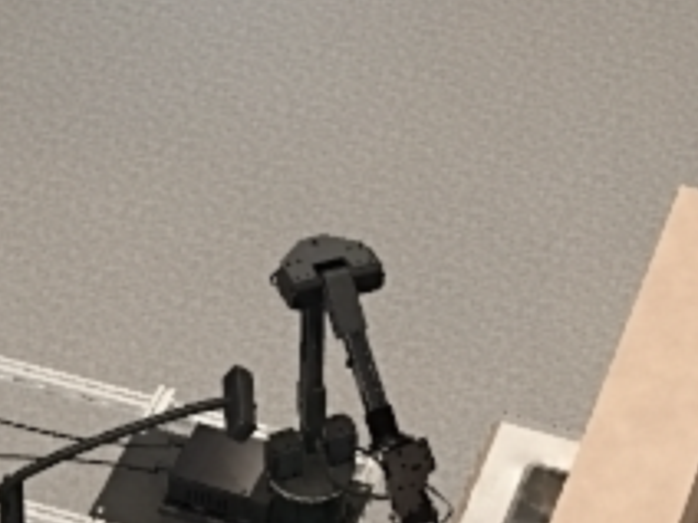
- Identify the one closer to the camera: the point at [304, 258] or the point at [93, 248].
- The point at [304, 258].
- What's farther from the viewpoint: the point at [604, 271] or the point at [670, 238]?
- The point at [604, 271].
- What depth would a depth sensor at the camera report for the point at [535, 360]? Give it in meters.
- Around 4.49 meters.
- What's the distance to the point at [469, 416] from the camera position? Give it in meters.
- Around 4.40 meters.
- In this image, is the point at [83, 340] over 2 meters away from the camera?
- Yes.
